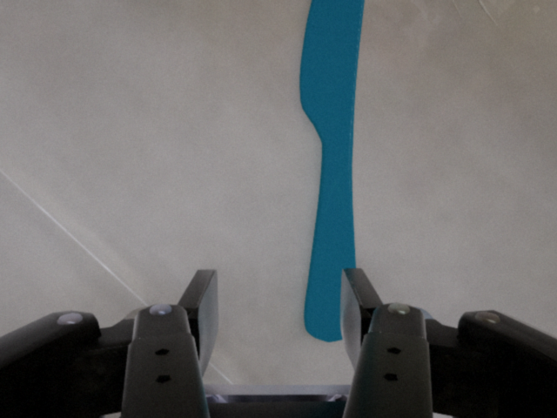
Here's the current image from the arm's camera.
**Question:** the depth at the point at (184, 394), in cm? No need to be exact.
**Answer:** 7 centimetres

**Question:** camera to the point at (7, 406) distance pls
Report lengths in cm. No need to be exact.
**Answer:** 8 centimetres

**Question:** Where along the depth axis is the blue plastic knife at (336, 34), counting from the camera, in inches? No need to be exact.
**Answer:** 7 inches

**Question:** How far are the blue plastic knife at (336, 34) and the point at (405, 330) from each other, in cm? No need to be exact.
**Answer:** 13 centimetres

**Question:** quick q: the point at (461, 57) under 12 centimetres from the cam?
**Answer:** no

